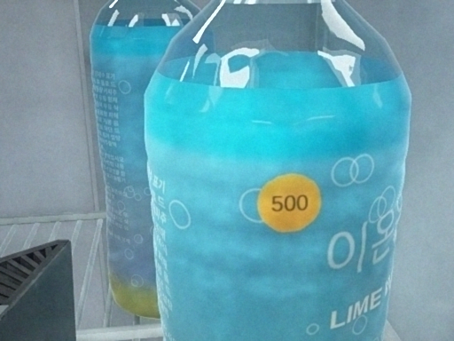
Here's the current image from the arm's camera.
Question: fingertips to the spot at (135,146) under 30 cm? Format: JSON
Answer: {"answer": true}

Question: Tell me how much farther the gripper must advance to line up with the spot at (121,53). In cm, please. Round it. Format: JSON
Answer: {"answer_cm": 12}

Question: For the fingers to point straight at the spot at (121,53), how much horizontal and vertical travel is needed (cm)? Round it. Format: JSON Count right and up as positive.
Answer: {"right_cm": -6, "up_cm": 6}

